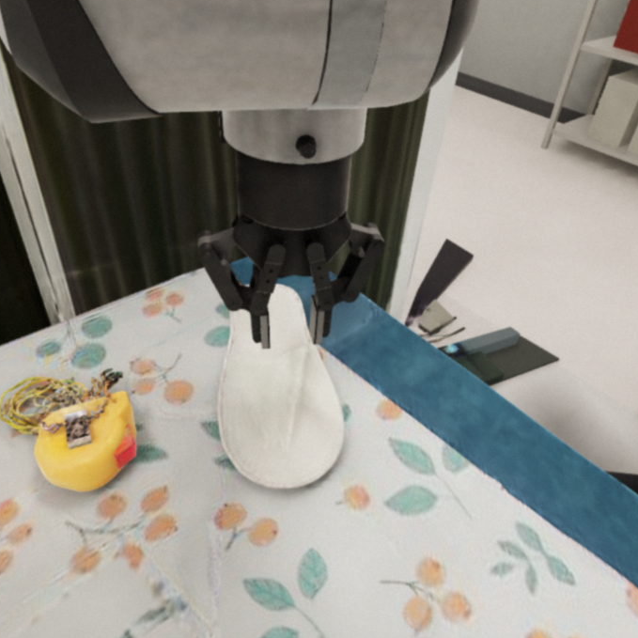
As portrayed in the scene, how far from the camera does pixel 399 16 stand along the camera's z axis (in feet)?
0.62

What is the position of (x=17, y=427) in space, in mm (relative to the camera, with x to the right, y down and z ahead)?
(-242, 87, 449)

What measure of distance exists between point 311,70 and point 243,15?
0.03 meters

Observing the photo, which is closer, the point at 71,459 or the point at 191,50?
the point at 191,50

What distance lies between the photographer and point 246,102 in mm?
215

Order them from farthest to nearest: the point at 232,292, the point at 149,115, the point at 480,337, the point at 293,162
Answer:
the point at 480,337
the point at 232,292
the point at 293,162
the point at 149,115

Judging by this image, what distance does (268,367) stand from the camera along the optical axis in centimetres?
53.2

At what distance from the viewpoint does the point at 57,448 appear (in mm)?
416

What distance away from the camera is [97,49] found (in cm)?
17.7

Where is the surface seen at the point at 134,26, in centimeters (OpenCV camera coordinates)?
(-5.8, -9.2, 17.4)

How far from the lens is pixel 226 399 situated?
1.644ft

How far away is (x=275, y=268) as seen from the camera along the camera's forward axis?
1.283 ft

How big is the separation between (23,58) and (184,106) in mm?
54

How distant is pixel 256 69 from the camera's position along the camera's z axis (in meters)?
0.20

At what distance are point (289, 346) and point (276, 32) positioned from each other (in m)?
0.40

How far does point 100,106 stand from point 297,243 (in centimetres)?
20.1

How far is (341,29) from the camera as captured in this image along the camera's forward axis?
0.619 feet

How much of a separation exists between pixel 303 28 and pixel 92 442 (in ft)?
1.14

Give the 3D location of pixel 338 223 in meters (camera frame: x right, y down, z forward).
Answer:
(0.014, -0.067, 0.383)

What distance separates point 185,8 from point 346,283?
0.895ft

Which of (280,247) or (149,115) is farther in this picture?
(280,247)

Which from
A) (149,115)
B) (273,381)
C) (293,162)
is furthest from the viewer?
(273,381)

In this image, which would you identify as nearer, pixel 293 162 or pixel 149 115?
pixel 149 115
